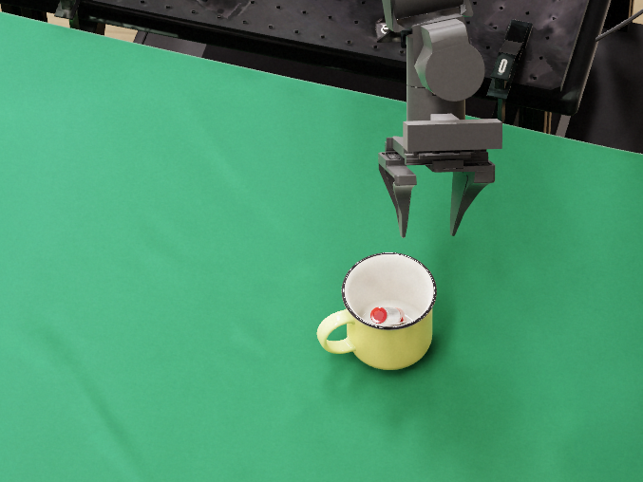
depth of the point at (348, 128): 11 feet
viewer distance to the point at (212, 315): 10 feet
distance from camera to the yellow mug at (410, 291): 10 feet
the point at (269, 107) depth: 11 feet
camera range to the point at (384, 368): 10 feet
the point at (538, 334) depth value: 10 feet
